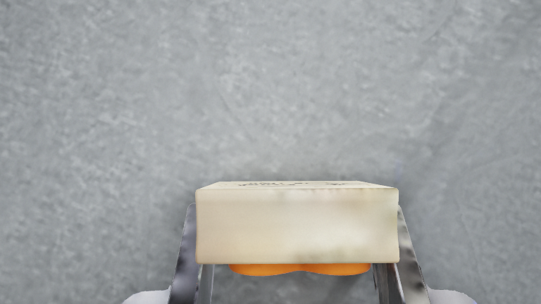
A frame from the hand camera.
How far into the scene is the surface at [104, 49], counting from the camera? (in mm)
=> approx. 158 mm
How much is the distance from the small tan wooden block seen at [320, 214] to the surface at [44, 84]? (in mm)
=> approx. 113 mm
Which is farther from the spot the photo was taken from, the surface at [44, 84] or the small tan wooden block seen at [320, 214]?
=> the surface at [44, 84]
If you measured from the camera, would the surface at [282, 230] or the surface at [188, 180] be closer?
=> the surface at [282, 230]
Give me the depth of the surface at [7, 79]. (in mm)
=> approx. 158 mm
How far into the scene is the surface at [289, 274], counting from the camera? (in mm)
=> approx. 155 mm
For this image, is the surface at [265, 145] less than 240 mm away from the camera? Yes or no?
=> yes
